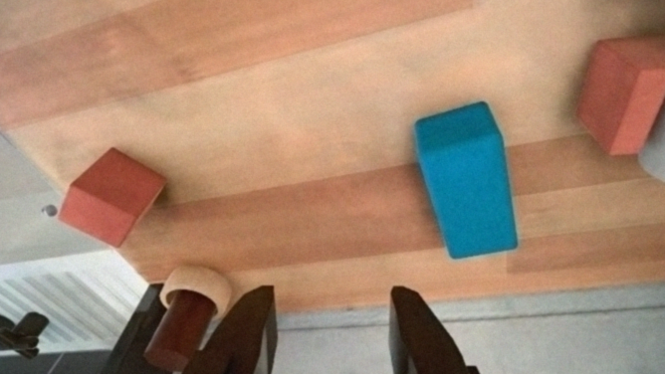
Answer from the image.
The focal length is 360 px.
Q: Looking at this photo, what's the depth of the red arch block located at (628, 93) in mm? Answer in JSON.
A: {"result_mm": 105}
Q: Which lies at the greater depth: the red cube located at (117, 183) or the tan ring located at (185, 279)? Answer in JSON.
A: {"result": "tan ring"}
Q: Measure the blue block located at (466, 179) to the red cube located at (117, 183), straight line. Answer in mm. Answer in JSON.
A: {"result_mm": 152}
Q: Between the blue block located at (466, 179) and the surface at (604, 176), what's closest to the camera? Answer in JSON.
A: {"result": "blue block located at (466, 179)"}
